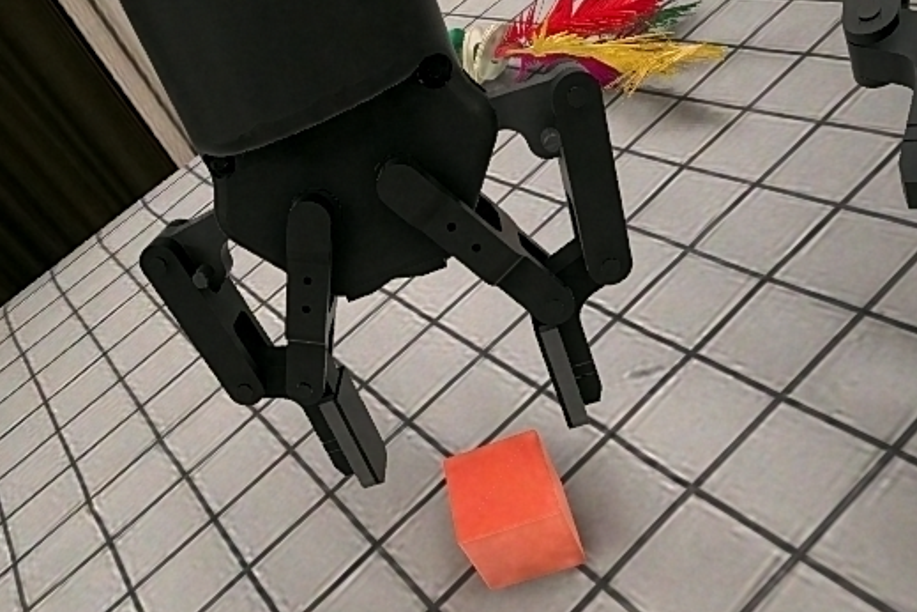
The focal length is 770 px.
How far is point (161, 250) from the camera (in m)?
0.225
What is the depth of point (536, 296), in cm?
22.0
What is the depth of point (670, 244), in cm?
35.0
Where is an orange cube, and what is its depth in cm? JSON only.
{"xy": [541, 536], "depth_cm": 25.4}
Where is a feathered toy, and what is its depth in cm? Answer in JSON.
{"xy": [492, 59], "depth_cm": 50.5}
